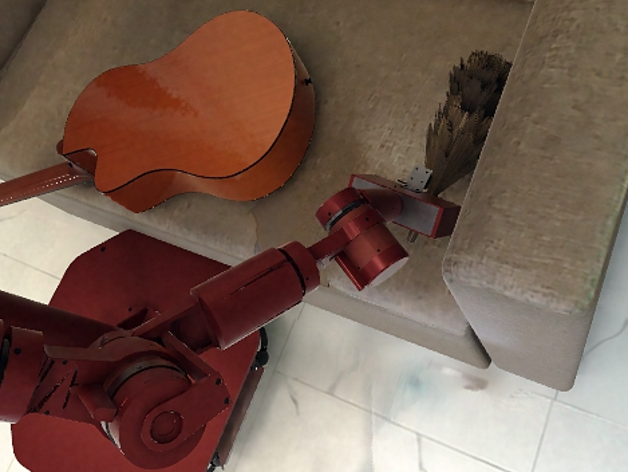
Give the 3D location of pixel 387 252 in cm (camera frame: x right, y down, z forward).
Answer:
(7.8, 1.8, 63.3)

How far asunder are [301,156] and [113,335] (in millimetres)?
615

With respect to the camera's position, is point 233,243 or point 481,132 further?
point 233,243

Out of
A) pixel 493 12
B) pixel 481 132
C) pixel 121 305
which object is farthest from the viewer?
pixel 121 305

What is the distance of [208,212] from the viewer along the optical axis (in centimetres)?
115.4

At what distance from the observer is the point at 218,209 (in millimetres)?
1146

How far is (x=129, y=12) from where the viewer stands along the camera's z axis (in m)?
1.425

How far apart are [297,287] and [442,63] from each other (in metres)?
0.645

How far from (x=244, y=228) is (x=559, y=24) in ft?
2.131

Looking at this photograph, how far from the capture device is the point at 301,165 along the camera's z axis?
1106 mm

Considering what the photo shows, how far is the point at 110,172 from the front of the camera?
111.5cm

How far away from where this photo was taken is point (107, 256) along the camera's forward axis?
1451mm

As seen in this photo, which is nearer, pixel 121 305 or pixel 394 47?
pixel 394 47

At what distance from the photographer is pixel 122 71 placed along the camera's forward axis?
1.201 meters

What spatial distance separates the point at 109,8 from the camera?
1.459m

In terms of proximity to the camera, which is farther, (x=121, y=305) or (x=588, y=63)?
(x=121, y=305)

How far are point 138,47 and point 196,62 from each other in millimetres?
313

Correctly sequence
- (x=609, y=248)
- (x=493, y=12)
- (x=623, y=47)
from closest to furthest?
(x=609, y=248), (x=623, y=47), (x=493, y=12)

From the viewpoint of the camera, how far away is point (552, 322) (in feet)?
1.994

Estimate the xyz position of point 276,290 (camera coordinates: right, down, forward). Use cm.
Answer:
(-3.6, 5.2, 58.8)

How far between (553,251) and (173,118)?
2.485ft

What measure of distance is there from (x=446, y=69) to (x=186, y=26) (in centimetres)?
61.2

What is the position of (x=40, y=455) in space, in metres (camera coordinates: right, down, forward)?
(-0.584, 0.467, 1.331)
